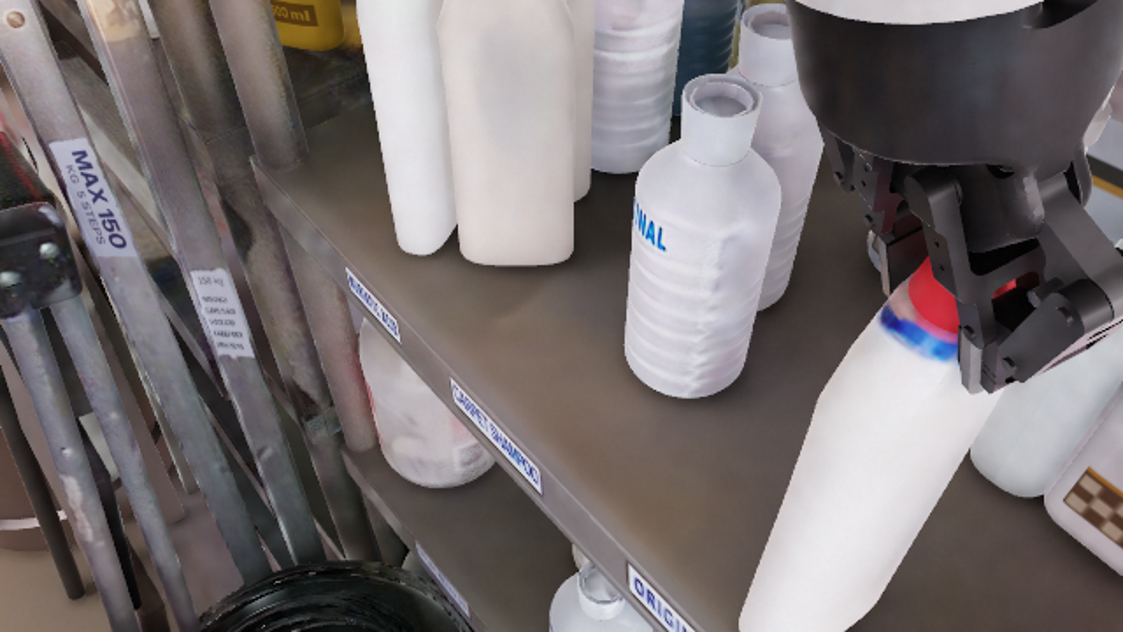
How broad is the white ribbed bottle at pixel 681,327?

To fit around the white ribbed bottle at pixel 681,327, the fingers should spread 8.2 cm.

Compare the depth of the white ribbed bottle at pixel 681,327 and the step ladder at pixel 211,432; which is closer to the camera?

Of the white ribbed bottle at pixel 681,327 and the step ladder at pixel 211,432, the shallower in depth is the white ribbed bottle.

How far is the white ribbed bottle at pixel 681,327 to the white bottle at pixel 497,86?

A string stretched from the white ribbed bottle at pixel 681,327 to the white bottle at pixel 497,86 would measure 19.3 cm.

